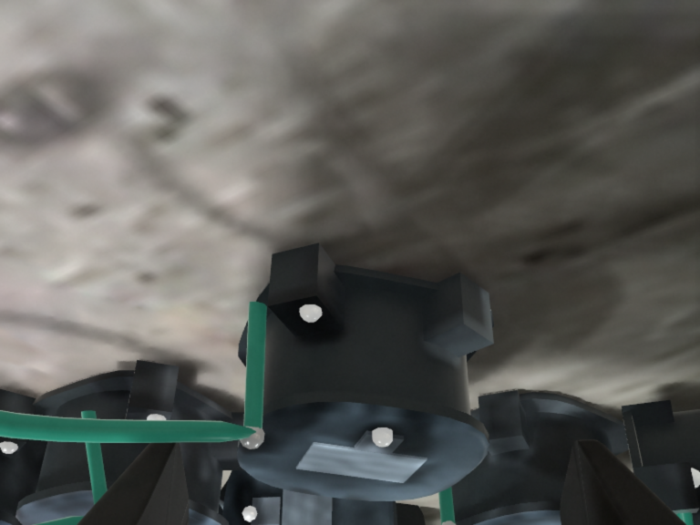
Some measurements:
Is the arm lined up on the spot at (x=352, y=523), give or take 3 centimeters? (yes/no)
No
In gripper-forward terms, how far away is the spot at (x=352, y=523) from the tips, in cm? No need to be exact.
3 centimeters more.
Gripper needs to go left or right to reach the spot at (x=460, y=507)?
For the spot at (x=460, y=507), it's right.
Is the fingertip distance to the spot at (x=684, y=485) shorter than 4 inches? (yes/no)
Yes
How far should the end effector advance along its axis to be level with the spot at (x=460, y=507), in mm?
23 millimeters along the approach axis.
